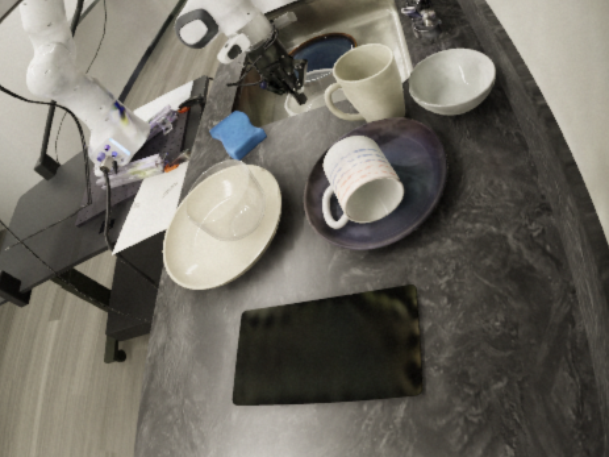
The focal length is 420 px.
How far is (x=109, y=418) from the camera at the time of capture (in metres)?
1.66

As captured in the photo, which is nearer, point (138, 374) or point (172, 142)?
point (172, 142)

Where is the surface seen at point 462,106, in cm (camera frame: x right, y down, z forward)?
(21.7, -17.2, 53.3)

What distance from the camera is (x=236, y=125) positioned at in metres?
0.79

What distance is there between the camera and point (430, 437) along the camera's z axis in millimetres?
383

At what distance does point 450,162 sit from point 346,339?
283mm

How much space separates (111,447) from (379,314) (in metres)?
1.70

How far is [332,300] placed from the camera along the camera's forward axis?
518 millimetres

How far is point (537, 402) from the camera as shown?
1.158 feet

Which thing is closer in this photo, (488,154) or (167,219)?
(488,154)

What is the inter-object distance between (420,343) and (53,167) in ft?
5.31

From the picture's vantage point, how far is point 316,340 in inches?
19.59

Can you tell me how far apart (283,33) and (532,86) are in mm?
891

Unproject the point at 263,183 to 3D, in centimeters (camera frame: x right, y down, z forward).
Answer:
(-6.5, -7.2, 66.3)

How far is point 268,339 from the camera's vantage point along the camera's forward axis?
52.7cm

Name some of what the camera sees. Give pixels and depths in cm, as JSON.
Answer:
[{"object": "cream mug", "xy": [370, 84], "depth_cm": 55.4}, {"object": "black rectangular slab", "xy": [366, 327], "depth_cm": 47.9}, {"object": "clear bowl", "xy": [233, 215], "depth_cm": 55.9}, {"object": "white mug", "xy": [378, 185], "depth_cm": 57.1}, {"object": "white bowl", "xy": [457, 86], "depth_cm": 61.7}, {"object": "blue sponge", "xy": [240, 142], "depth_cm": 75.3}]

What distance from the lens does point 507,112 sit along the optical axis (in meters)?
0.56

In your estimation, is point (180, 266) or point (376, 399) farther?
point (180, 266)
